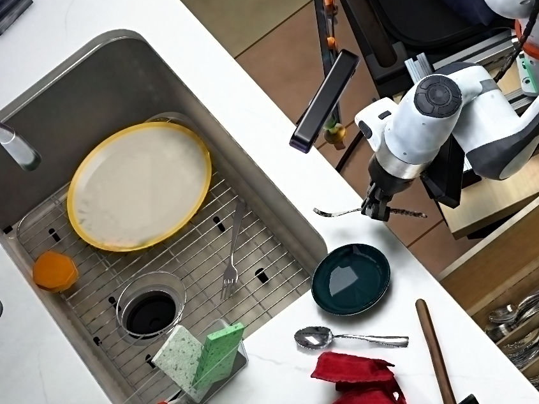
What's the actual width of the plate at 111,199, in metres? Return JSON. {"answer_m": 0.27}
